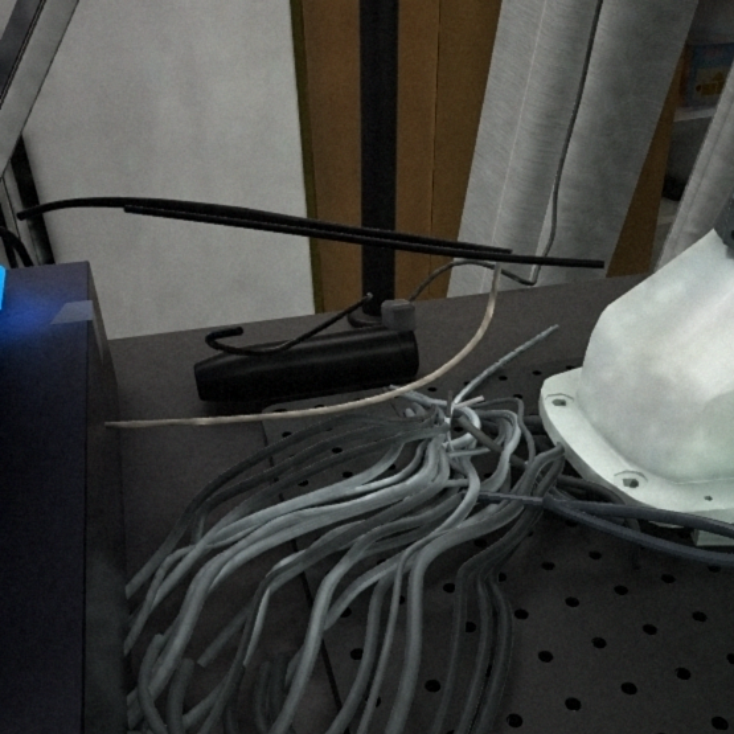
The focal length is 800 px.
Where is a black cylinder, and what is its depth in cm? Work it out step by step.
Pixel: (392, 352)
Edge pixels: (194, 370), (415, 337)
Apparent size = sqrt((415 - 194)^2 + (370 - 337)^2) = 223 px
Real size ≈ 14.8 cm
Distance from the camera = focal length * real size / apparent size = 800 * 14.8 / 223 = 53.1 cm
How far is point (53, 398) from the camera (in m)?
0.369
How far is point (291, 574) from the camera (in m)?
0.365
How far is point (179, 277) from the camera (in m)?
1.541
